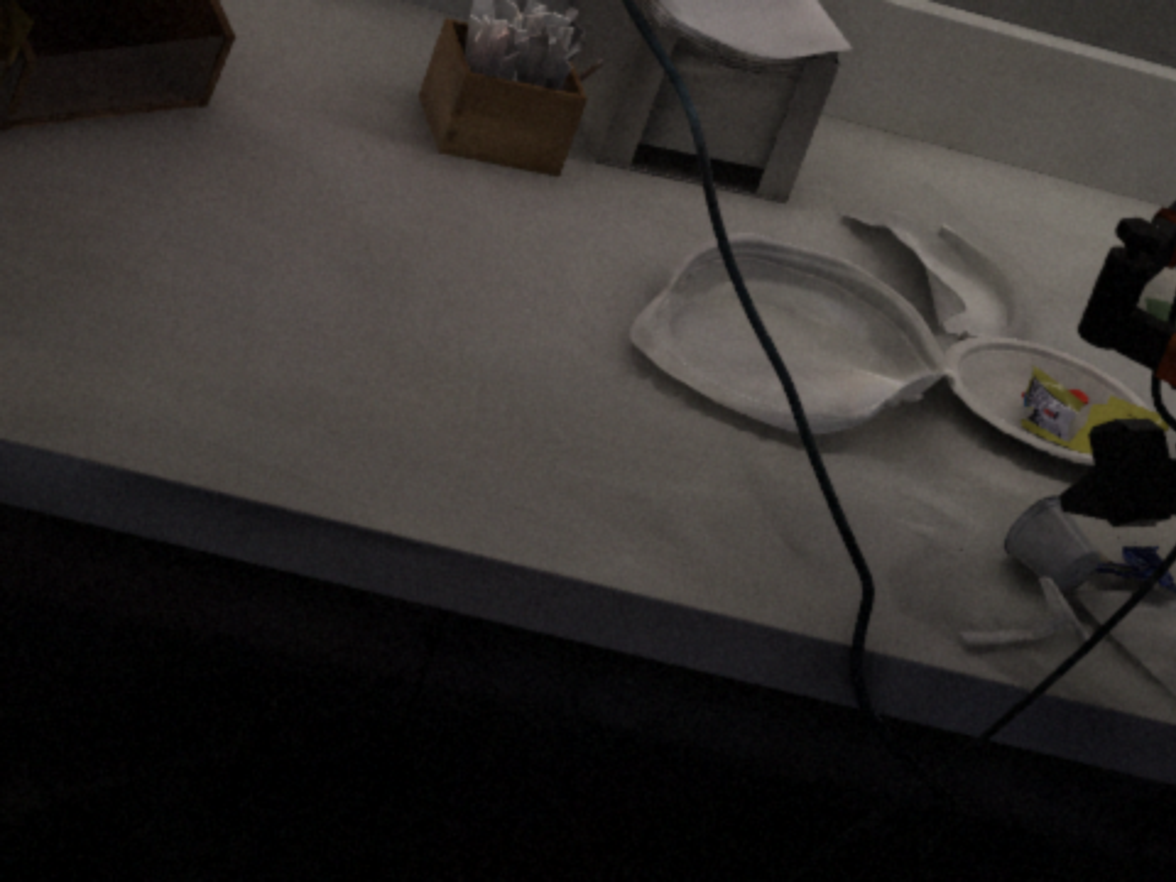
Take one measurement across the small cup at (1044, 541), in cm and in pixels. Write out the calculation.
Physical size ≈ 5.7 cm
Endpoints: (1023, 512), (1077, 586)
Size in the image = √((1077 - 1023)² + (586 - 512)²) = 92 px
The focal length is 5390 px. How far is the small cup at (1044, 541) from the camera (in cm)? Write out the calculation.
Depth = focal length × physical size / size in the image = 5390 × 5.7 / 92 = 333.9 cm
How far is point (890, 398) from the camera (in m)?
3.389
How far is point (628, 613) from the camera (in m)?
3.145
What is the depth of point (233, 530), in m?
3.090
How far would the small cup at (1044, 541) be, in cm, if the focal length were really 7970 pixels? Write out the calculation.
Depth = focal length × physical size / size in the image = 7970 × 5.7 / 92 = 493.8 cm
